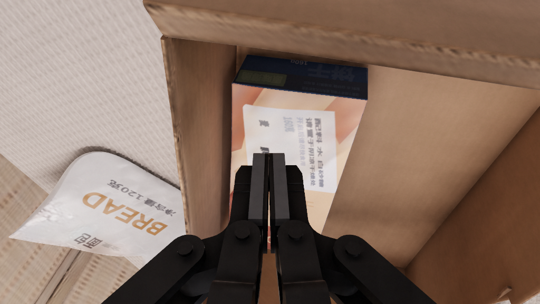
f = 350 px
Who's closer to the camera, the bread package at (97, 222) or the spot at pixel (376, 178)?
spot at pixel (376, 178)
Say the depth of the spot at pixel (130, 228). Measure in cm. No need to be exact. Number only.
42
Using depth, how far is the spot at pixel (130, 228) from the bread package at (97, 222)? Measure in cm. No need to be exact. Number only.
4
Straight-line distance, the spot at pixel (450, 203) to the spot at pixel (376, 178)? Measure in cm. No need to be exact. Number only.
8
